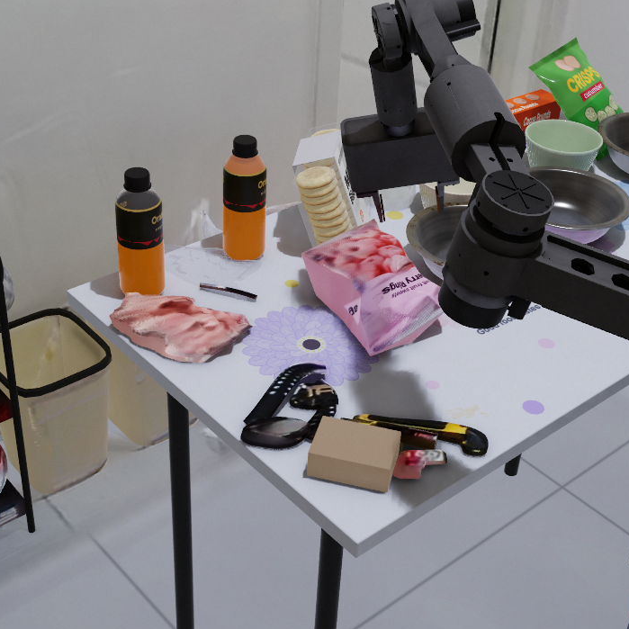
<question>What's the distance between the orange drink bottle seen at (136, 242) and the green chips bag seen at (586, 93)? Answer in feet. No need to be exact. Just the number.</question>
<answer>3</answer>
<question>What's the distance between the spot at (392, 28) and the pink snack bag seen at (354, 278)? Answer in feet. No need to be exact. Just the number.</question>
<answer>1</answer>
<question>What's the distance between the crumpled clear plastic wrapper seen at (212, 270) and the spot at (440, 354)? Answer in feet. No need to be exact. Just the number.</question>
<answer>1</answer>
